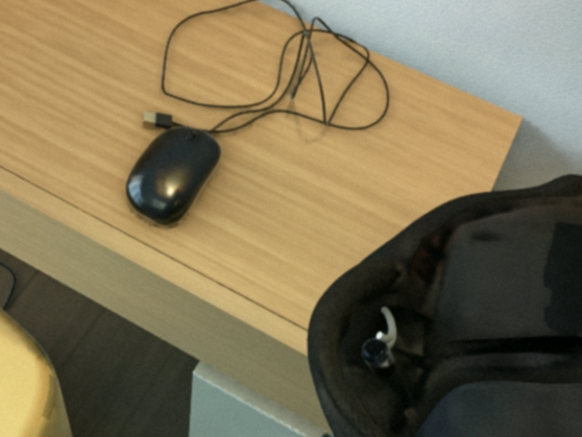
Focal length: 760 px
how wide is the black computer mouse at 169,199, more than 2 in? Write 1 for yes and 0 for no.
1
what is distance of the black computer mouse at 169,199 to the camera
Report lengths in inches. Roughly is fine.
27 in
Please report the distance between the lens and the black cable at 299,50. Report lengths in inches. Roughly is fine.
30 in
